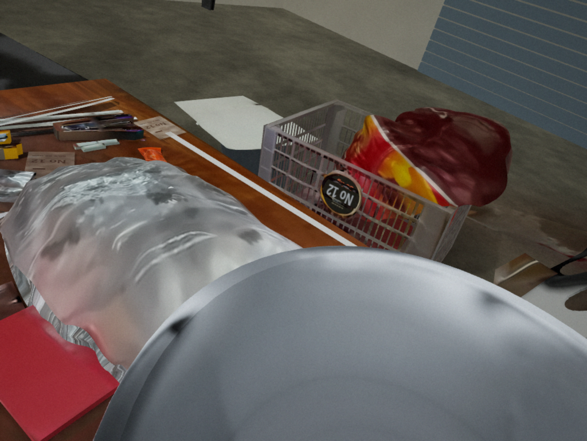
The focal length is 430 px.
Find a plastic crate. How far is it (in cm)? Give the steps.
Position in the image: (339, 197)
Edge pixels: (277, 120), (457, 235)
Apparent size = sqrt((457 - 277)^2 + (235 - 120)^2) = 214 px
Actual size ≈ 47.3 cm
Distance = focal length * actual size / apparent size = 430 * 47.3 / 214 = 95.0 cm
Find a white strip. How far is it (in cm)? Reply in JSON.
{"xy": [182, 141], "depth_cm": 62.2}
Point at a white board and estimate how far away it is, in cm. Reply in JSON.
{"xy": [236, 120], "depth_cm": 117.0}
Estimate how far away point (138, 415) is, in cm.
19.3
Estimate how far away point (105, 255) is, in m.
0.343
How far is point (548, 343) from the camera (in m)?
0.298
